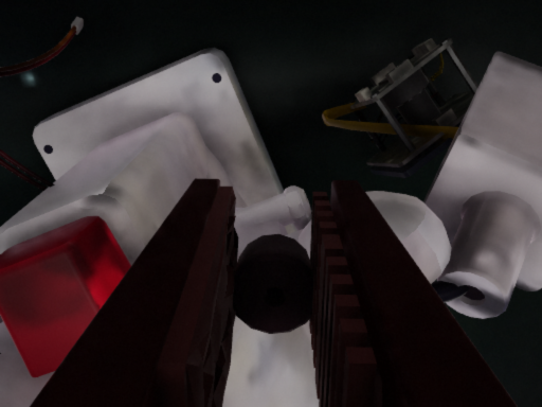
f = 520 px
(1) Checking: how far is the small dark purple cylinder @ (x=273, y=268) from point (x=535, y=87)? Tell me briefly.
Solution: About 13.7 cm.
(2) Checking: how far is point (x=30, y=320) from point (x=11, y=128)? Tell me briefly.
Solution: About 17.6 cm.
(3) Checking: how far is point (x=26, y=259) from point (x=239, y=395)? Tell me briefly.
Solution: About 6.5 cm.
(4) Checking: how far is point (x=500, y=182) from point (x=179, y=170)? Tell me briefly.
Solution: About 11.9 cm.
(5) Verify: point (x=11, y=128) has smaller depth from the camera than the small dark purple cylinder @ (x=273, y=268). Reply YES or NO.
Solution: NO
